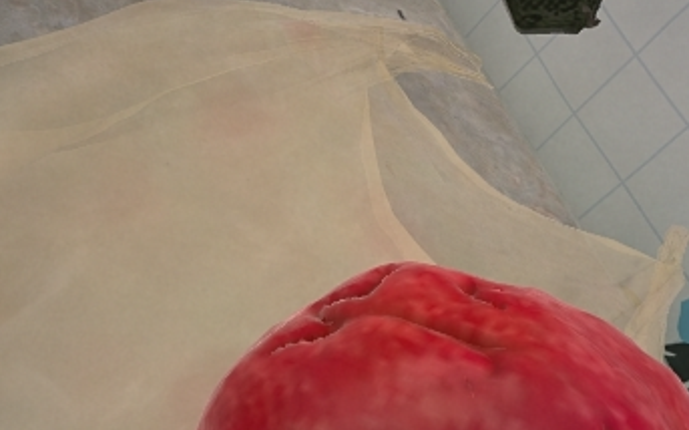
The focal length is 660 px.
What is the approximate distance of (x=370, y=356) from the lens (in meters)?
0.068

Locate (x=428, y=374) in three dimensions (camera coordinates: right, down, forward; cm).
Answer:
(0.8, 1.6, 6.5)

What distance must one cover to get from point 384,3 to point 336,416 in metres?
0.570

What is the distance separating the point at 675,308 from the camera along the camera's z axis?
51.0 centimetres

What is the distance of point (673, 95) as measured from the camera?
50.7 centimetres

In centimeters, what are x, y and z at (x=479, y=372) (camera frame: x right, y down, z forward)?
(1.3, 1.6, 6.3)

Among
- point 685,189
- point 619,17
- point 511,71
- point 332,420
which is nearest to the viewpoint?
point 332,420

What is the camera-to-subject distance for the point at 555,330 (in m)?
0.068

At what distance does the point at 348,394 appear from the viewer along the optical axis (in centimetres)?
6.5

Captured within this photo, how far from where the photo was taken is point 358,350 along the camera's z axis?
0.069 m

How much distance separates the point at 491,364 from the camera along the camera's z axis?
0.211 feet

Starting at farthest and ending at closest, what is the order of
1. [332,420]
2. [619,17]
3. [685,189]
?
[619,17], [685,189], [332,420]

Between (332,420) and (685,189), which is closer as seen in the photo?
(332,420)

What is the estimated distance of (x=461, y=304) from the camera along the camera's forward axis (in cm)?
7.4

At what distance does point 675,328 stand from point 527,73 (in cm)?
26.9

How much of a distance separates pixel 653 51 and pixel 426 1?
219 mm

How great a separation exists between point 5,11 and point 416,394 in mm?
386

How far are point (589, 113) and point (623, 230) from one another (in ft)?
0.351

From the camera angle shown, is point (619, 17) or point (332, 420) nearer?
point (332, 420)

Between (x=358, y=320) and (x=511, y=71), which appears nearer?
(x=358, y=320)

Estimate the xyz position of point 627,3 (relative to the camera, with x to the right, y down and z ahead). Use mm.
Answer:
(234, -175, 535)

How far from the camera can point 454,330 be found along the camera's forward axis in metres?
0.070

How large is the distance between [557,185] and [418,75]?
0.543 feet
